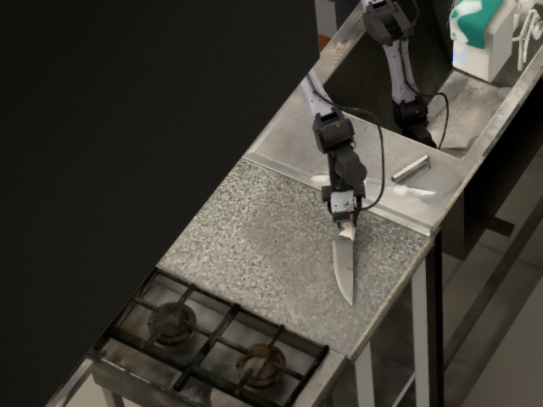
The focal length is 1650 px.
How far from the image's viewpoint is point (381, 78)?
4505 mm

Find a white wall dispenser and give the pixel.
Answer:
[478,63]

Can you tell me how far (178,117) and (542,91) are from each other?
2.093 m

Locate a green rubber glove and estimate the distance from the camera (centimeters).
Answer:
(463, 25), 373.0 centimeters

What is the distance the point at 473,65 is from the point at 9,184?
73.83 inches

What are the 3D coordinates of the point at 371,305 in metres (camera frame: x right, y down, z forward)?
(0.232, 0.238, 3.844)

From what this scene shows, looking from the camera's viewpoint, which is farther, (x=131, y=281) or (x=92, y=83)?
(x=131, y=281)

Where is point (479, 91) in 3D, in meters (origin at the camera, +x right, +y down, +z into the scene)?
(0.596, -0.322, 4.737)

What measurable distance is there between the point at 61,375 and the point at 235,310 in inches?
53.71

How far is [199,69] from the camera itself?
8.301ft

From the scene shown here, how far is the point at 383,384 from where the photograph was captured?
4226mm

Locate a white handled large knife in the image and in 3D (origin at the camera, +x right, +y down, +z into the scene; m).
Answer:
[344, 279], at (0.172, 0.178, 3.883)

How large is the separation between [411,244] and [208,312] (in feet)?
1.675

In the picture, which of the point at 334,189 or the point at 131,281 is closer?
the point at 131,281

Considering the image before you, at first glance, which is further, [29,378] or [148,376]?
[148,376]

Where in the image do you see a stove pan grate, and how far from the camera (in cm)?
[238, 393], 370.9 cm

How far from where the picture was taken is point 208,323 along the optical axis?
12.910 feet

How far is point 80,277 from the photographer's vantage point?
2.445 meters

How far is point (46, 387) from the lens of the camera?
2480 millimetres

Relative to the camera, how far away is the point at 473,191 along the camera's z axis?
4.231 metres

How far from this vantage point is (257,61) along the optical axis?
106.04 inches
